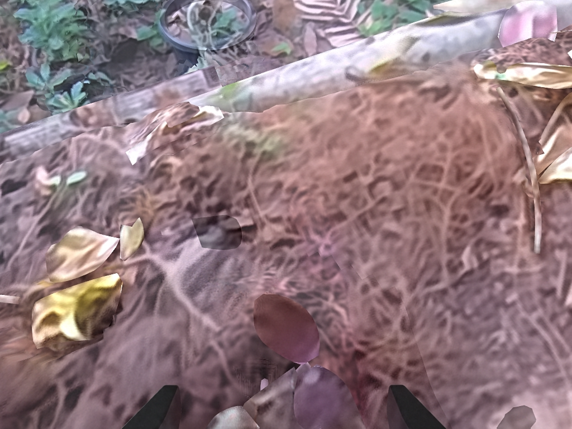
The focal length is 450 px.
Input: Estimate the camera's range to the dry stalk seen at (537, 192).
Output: 23.5cm
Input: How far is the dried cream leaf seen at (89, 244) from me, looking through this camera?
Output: 23.5cm
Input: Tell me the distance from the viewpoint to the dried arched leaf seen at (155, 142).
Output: 26.7cm
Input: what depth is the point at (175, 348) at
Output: 16.8cm
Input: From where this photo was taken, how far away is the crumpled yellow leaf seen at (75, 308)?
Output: 20.0cm
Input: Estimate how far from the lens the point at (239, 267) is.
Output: 22.6cm
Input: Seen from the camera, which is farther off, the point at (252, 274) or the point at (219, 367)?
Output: the point at (252, 274)
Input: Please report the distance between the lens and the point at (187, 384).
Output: 15.5cm
